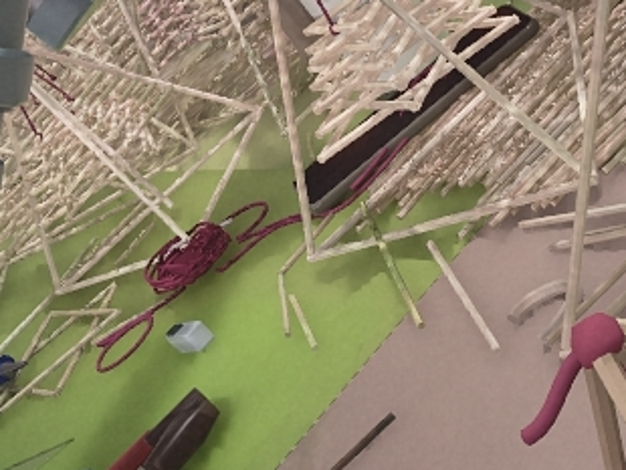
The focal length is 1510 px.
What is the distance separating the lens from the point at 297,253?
85.1 centimetres

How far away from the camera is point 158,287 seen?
93.0cm

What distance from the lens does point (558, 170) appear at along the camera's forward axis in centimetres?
70.1

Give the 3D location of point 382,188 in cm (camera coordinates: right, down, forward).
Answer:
(3.8, -2.5, 81.7)

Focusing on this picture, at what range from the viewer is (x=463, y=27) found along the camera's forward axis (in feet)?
2.34

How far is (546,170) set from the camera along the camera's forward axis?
2.315 ft

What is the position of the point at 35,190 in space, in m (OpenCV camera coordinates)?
(-0.189, -0.030, 1.027)

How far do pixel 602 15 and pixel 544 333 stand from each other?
0.15 metres

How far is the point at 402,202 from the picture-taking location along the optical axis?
80.3cm

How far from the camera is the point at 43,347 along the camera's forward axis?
104.2 centimetres

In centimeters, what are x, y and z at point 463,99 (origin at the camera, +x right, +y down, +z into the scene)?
(8.5, -7.7, 85.2)

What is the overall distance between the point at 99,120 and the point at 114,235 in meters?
0.16

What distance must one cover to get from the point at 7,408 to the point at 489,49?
389mm

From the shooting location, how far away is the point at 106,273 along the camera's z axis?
3.433ft

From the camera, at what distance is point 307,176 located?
91.4 centimetres
